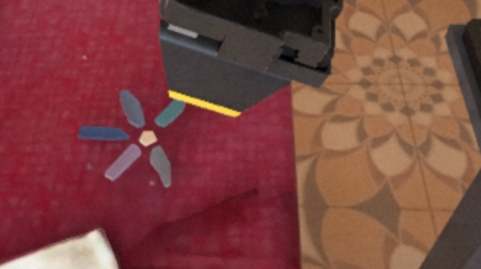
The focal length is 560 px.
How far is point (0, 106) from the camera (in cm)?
36.9
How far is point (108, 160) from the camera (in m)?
0.34
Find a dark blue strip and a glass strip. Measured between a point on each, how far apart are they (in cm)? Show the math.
Dark blue strip: at (85, 131), depth ≈ 34.8 cm
Glass strip: at (128, 103), depth ≈ 35.9 cm
Offset across the image ≈ 3.1 cm
Depth offset = 35.9 - 34.8 = 1.1 cm
Distance = sqrt(offset across the image^2 + depth offset^2) = sqrt(3.1^2 + 1.1^2) = 3.3 cm
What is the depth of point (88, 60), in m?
0.39
